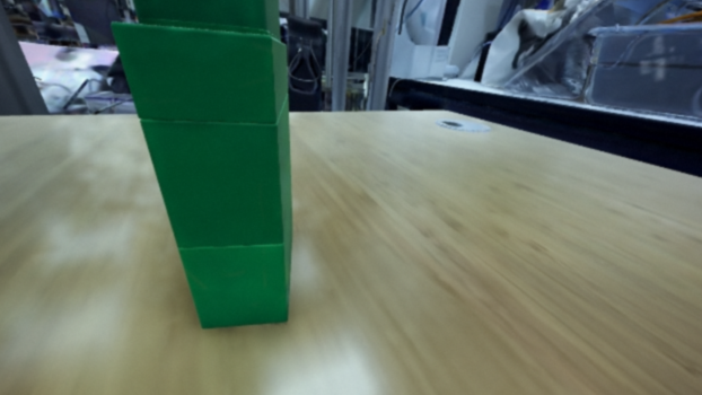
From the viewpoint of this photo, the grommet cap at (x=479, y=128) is 45 centimeters away.
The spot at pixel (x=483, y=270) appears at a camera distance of 14 centimeters.
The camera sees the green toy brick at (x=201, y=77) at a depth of 6 centimeters.
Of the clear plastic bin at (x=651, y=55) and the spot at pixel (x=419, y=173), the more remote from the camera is the clear plastic bin at (x=651, y=55).
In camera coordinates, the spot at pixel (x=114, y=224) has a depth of 15 centimeters.
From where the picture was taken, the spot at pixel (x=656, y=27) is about 43 centimeters away.
